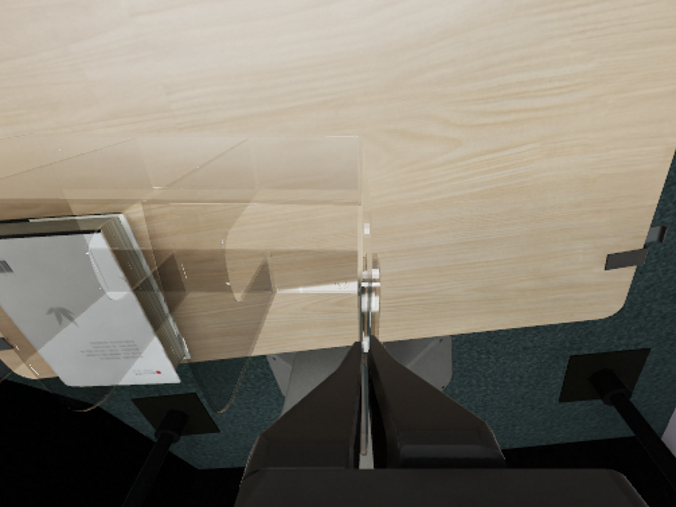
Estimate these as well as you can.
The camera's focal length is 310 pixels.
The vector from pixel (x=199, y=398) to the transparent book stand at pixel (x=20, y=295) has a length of 65.1 in.
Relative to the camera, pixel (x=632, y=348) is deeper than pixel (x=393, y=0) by 40.8 in.
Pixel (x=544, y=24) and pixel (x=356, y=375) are 11.2 in apart.
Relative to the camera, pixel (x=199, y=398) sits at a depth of 62.3 in.
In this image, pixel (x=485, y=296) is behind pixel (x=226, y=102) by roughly 3.6 in.
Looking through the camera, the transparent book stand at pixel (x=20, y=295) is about 6.1 in away.
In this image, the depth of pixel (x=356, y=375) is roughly 3.8 in.
